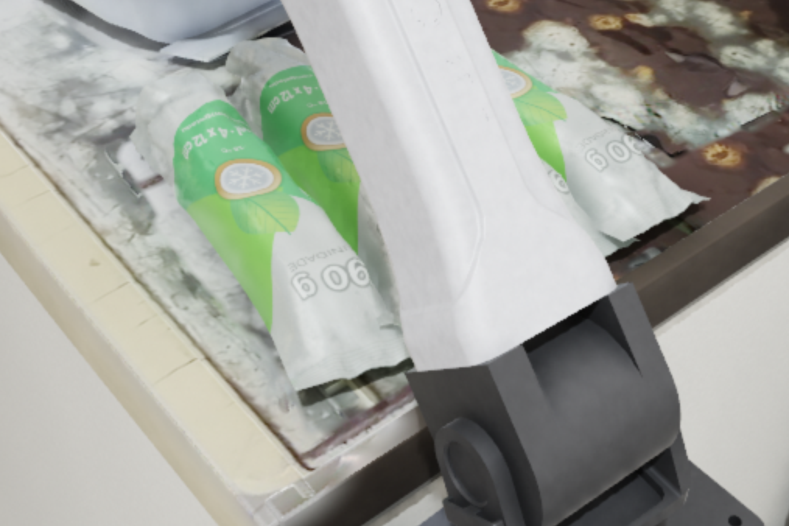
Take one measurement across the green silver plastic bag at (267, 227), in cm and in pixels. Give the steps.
True size ≈ 5.4 cm
Edge pixels: (222, 258), (312, 198)
Size in pixels = √((312 − 222)² + (258 − 198)²) = 108 px
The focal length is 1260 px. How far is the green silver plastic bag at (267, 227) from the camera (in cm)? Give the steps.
Distance = focal length × true size / size in pixels = 1260 × 5.4 / 108 = 63.0 cm
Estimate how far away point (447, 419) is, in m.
0.444
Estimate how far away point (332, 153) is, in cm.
64.9
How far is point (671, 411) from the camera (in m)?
0.447
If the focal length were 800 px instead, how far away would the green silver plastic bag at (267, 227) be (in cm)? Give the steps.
Distance = focal length × true size / size in pixels = 800 × 5.4 / 108 = 40.0 cm
